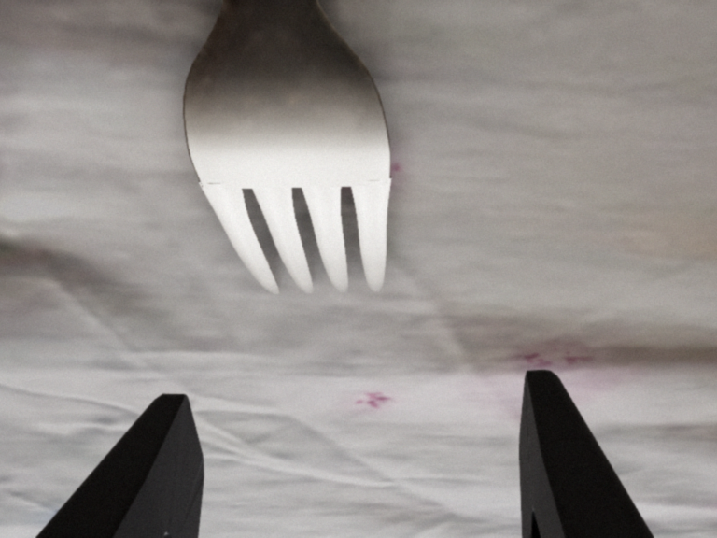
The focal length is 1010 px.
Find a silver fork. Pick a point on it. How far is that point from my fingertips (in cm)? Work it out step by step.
Where the fingertips would meet: at (358, 416), depth: about 11.7 cm
Silver fork: at (288, 65), depth: about 10.9 cm
Ahead = object depth - fingertip depth = 10.9 - 11.7 = -0.8 cm
Right of the fingertips: about -0.7 cm
Down from the fingertips: about -3.9 cm
Total distance = sqrt(ahead^2 + right^2 + down^2) = sqrt((-0.8)^2 + (-0.7)^2 + (-3.9)^2) = 4.0 cm
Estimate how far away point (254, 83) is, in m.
0.111
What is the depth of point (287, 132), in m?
0.116
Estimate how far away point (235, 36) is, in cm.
10.7
